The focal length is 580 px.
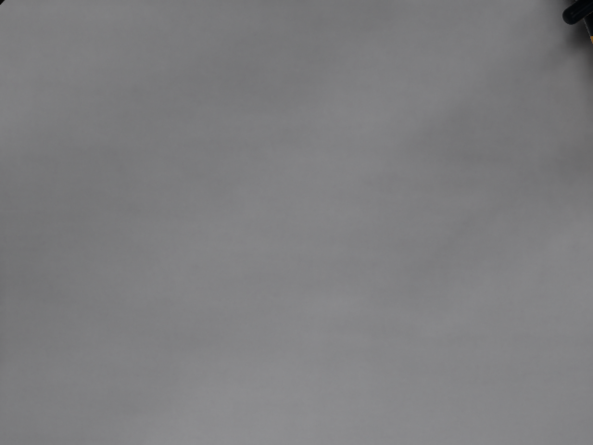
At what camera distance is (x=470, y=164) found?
0.197 metres

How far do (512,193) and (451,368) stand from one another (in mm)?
68

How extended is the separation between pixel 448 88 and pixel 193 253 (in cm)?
10.6

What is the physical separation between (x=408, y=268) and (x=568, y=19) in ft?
0.306

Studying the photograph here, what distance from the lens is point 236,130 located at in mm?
198

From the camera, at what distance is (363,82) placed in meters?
0.193

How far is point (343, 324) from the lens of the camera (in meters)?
0.212

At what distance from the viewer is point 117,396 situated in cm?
22.2

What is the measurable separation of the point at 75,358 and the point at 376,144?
138 millimetres

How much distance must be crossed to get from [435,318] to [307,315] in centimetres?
4.7

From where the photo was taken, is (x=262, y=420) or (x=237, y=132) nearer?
(x=237, y=132)

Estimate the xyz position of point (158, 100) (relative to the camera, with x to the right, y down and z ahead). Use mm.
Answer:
(-47, -42, 197)

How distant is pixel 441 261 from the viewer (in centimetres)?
20.5

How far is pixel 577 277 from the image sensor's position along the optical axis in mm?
204

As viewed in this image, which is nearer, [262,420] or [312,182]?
[312,182]

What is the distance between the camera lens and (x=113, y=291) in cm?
21.3

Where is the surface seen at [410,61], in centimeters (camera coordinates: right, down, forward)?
(3.8, -5.3, 19.1)

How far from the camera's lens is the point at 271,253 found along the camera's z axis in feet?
0.679

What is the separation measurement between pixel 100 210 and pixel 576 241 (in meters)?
0.168

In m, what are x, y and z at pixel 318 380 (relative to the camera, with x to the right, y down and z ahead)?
(0.008, 0.059, 0.217)
